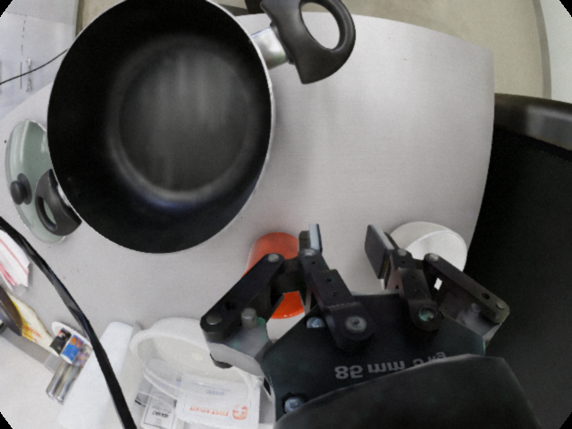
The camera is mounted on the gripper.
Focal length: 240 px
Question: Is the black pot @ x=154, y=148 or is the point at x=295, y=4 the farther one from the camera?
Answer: black pot @ x=154, y=148

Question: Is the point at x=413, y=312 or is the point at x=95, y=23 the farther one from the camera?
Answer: point at x=95, y=23

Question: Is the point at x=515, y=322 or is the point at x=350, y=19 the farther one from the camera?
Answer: point at x=515, y=322

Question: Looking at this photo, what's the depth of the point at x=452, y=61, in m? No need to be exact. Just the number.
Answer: 0.22

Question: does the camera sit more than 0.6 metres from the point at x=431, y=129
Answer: no

